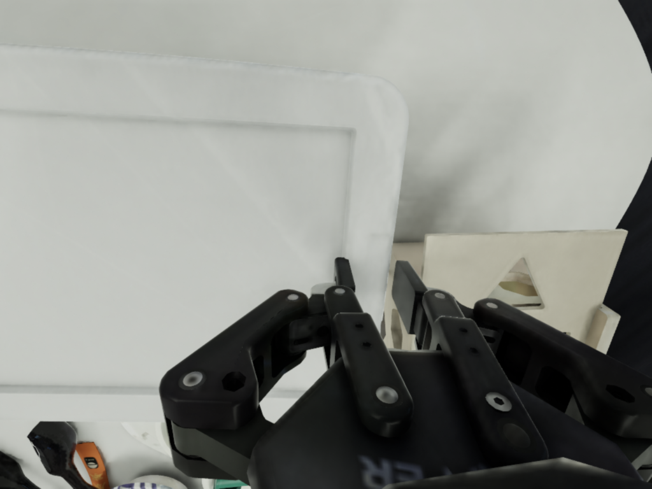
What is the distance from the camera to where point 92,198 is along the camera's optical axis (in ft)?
0.503

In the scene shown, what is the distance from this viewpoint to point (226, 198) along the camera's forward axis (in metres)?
0.155

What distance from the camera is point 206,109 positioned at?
13.6 cm

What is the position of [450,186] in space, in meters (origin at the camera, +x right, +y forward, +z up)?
(0.126, 0.319, 0.059)

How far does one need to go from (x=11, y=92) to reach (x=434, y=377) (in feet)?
0.641

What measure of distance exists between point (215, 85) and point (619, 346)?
1.856 m

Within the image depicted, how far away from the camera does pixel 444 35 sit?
10.65 inches

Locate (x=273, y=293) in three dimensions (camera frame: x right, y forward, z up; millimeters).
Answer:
(-29, 174, -27)

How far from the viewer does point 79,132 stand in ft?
0.468

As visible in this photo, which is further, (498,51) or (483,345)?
(498,51)

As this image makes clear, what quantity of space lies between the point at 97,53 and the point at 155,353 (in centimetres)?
15.4

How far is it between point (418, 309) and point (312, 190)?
0.243 feet

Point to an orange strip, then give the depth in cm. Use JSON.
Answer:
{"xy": [97, 474], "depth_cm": 46.4}

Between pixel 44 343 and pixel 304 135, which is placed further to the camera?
pixel 44 343

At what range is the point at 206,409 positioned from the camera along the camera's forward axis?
0.073m

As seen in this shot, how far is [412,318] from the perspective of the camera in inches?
5.41

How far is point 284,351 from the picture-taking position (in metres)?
0.120

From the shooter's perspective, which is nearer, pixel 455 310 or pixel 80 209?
pixel 455 310
